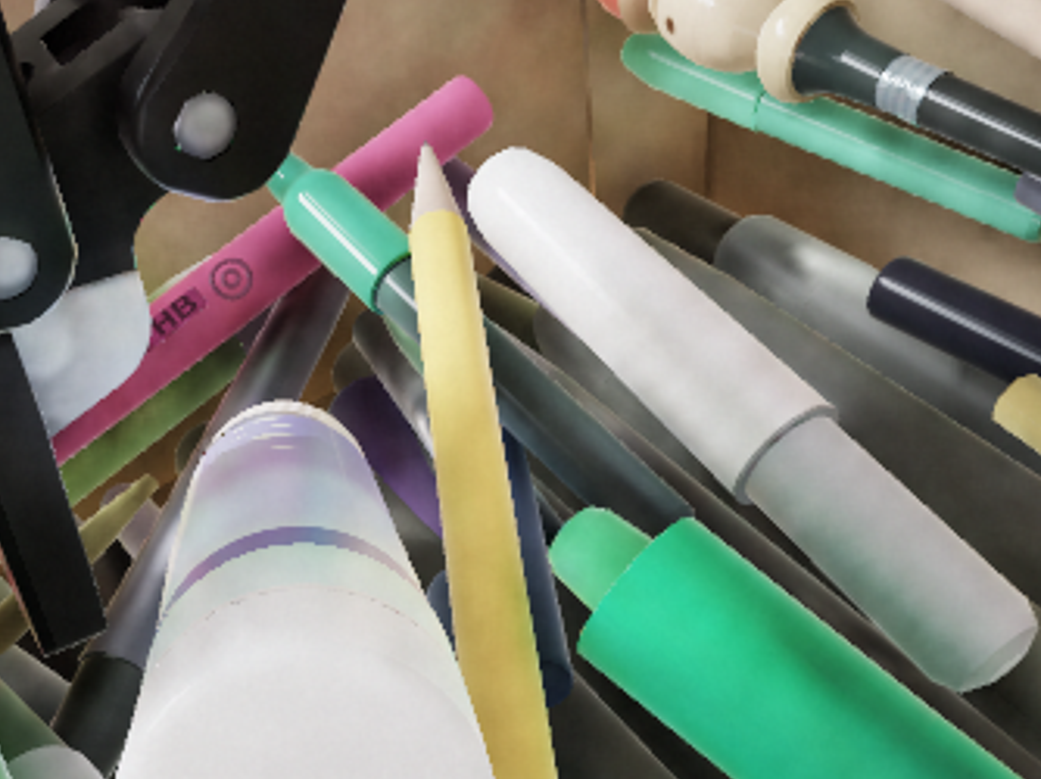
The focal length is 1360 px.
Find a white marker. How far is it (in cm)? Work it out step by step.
Pixel: (917, 602)
Endpoints: (769, 439), (1006, 672)
Span in pixels = sqrt((1006 - 769)^2 + (672 - 439)^2) = 332 px
Real span ≈ 2.9 cm
Distance from the camera = focal length * real span / span in pixels = 1360 * 2.9 / 332 = 11.9 cm
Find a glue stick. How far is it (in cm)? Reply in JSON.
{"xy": [266, 493], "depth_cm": 11.1}
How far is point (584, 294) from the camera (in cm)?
14.0
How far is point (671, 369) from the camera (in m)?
0.133
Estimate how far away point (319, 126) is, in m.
0.204
